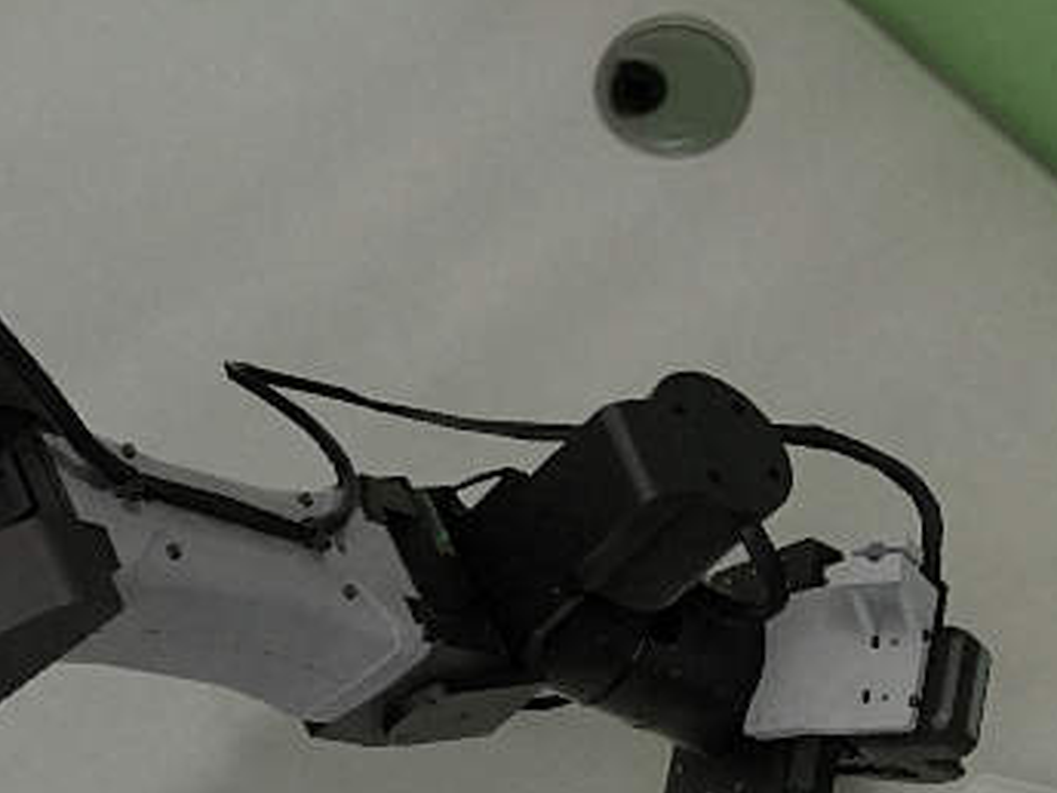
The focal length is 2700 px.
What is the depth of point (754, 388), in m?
1.108
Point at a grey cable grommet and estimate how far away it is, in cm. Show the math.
Pixel: (699, 102)
Opposite edges: (596, 89), (748, 89)
Apparent size = 748 − 596 = 152 px
Real size ≈ 6.4 cm
Depth = focal length × real size ÷ apparent size = 2700 × 6.4 ÷ 152 = 113.7 cm
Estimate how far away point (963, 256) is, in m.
1.118
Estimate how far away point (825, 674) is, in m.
0.914
